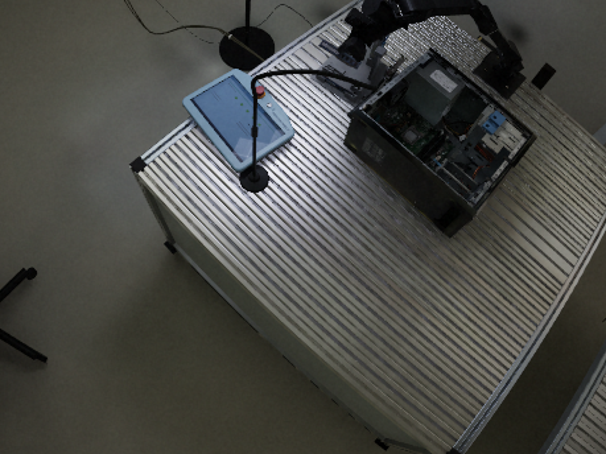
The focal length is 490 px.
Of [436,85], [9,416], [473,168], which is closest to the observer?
[436,85]

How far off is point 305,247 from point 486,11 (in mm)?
845

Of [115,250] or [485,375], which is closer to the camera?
[485,375]

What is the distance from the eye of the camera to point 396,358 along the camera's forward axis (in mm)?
1220

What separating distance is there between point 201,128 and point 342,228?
0.488 m

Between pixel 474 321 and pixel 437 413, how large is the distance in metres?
0.274

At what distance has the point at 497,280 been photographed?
51.72 inches

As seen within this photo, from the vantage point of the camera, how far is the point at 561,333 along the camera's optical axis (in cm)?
209.4

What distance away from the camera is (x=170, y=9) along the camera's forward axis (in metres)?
2.528

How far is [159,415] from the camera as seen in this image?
6.053ft

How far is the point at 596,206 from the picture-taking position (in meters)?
1.428

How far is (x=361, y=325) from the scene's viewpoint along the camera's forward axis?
124.3 centimetres

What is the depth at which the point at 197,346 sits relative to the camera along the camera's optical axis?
6.418 ft

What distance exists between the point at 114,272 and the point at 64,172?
561 mm

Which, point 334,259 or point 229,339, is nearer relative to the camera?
point 334,259

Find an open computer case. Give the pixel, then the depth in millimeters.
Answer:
(507, 135), 1294 millimeters

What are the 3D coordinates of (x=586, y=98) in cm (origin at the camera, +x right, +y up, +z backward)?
(148.1, 65.4, -220.2)

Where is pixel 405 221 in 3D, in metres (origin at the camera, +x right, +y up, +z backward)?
(0.287, 0.015, -1.353)
